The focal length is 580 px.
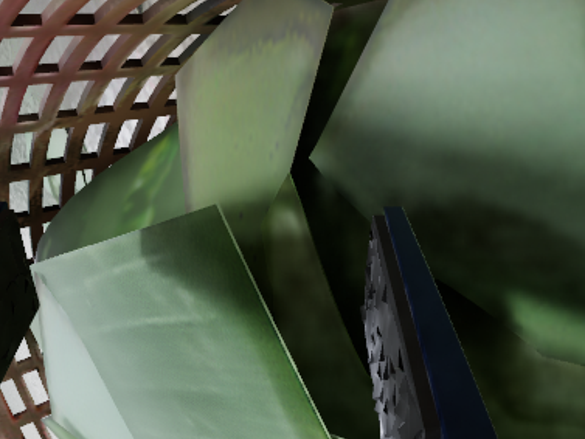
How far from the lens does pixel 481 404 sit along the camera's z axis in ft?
0.215

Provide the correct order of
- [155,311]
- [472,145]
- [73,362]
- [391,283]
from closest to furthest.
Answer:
1. [391,283]
2. [472,145]
3. [155,311]
4. [73,362]

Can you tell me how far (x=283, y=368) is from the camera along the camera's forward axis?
0.106 metres

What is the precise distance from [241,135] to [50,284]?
93mm

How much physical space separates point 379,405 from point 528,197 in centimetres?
4.8

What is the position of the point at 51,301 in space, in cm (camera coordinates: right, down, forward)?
(-8.4, 3.1, 19.1)

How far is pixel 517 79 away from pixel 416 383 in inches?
2.26

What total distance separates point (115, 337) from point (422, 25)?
0.120m

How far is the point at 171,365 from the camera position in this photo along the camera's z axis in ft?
0.464

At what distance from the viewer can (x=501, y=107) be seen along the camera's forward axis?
0.330ft

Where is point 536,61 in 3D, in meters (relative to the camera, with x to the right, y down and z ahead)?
(0.043, -0.026, 0.091)

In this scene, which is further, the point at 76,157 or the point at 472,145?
the point at 76,157

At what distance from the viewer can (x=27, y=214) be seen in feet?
0.734

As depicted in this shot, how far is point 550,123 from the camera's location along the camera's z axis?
0.312ft

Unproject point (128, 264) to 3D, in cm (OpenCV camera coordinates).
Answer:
(-3.9, 1.1, 13.5)

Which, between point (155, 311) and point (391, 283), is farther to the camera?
point (155, 311)

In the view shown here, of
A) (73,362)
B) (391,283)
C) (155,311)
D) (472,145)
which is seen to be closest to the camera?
(391,283)

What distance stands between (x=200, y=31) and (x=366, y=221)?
72mm

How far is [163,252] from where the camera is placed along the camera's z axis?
11.9cm

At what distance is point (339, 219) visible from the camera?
0.145m

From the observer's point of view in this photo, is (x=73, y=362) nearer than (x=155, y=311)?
No

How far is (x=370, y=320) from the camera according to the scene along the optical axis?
10.7cm
